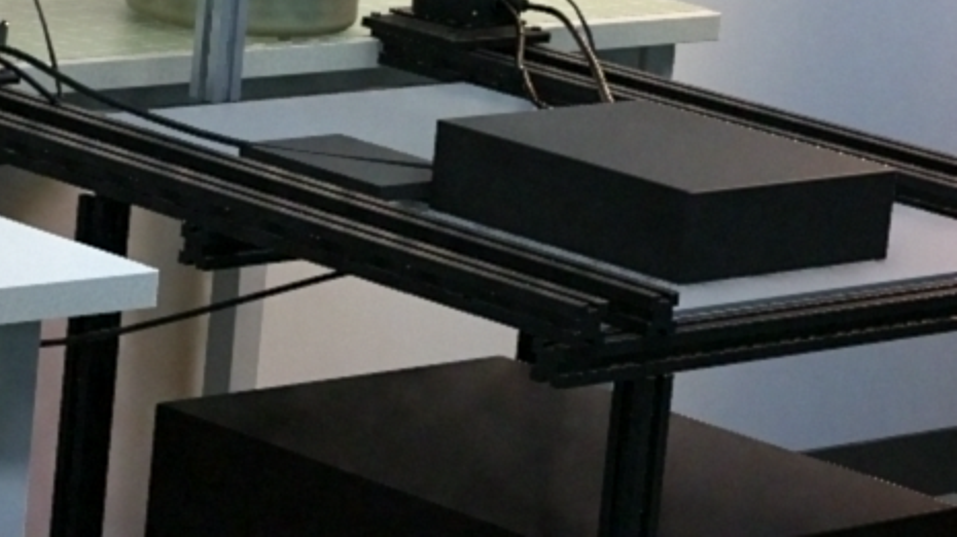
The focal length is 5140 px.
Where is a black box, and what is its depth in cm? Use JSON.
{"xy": [743, 188], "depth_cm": 368.1}
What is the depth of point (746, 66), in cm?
569.9
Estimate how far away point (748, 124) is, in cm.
416.8
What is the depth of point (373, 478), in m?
3.85
